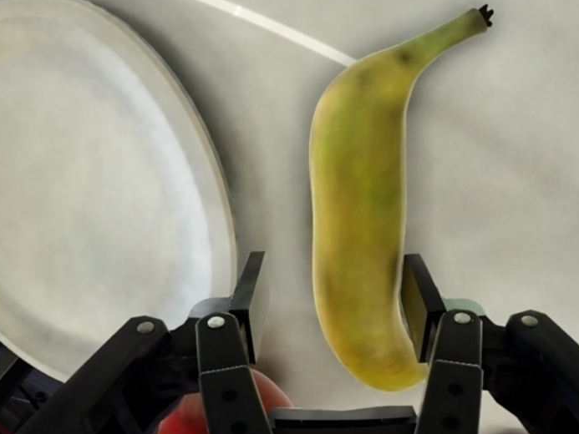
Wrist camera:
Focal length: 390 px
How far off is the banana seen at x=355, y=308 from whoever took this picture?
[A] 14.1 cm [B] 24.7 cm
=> A
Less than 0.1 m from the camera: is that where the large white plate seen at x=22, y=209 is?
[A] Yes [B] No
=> B
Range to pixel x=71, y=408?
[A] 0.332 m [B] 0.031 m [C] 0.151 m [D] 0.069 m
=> D
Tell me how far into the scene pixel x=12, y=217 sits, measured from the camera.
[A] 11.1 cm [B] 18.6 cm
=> B
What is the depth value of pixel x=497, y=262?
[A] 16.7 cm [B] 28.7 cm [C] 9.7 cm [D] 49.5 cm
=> A
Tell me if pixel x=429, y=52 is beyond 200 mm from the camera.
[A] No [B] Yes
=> A
